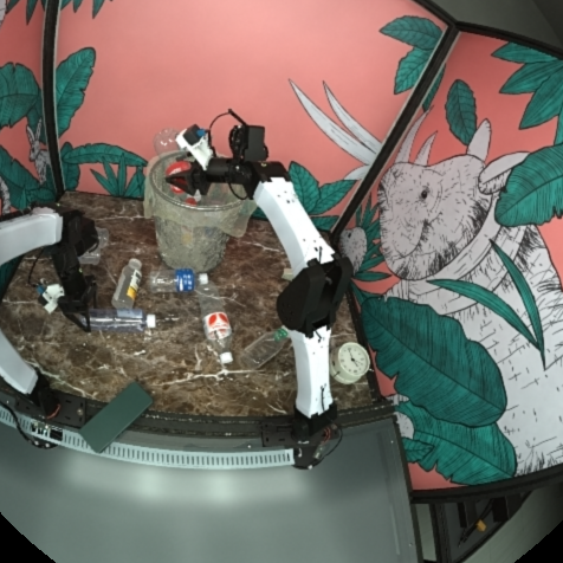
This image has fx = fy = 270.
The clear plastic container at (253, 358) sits 625 mm from the camera.
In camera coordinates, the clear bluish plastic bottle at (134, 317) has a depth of 520 mm.
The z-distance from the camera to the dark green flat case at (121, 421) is 454 mm.
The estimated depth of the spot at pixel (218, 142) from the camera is 785 mm.
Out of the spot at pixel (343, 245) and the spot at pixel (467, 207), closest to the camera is the spot at pixel (467, 207).
